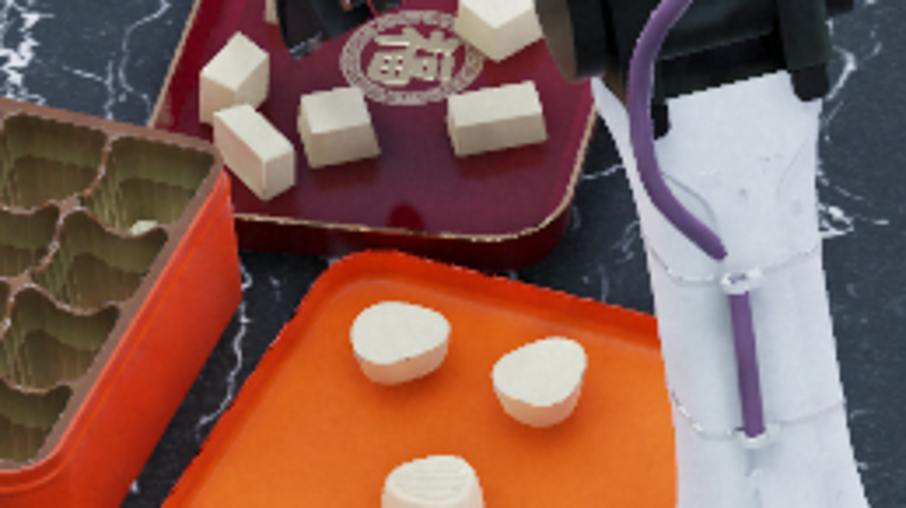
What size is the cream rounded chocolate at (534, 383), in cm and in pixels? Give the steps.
True size ≈ 3.3 cm
Edge pixels: (493, 383), (583, 383)
Size in pixels = 583 − 493 = 90 px
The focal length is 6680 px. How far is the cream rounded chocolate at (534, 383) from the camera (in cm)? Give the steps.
Distance from the camera = focal length × true size / size in pixels = 6680 × 3.3 / 90 = 244.9 cm
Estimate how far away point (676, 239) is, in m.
2.05
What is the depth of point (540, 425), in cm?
241.2
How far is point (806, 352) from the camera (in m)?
2.08
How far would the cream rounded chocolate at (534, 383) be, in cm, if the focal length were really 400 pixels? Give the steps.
Distance from the camera = focal length × true size / size in pixels = 400 × 3.3 / 90 = 14.7 cm
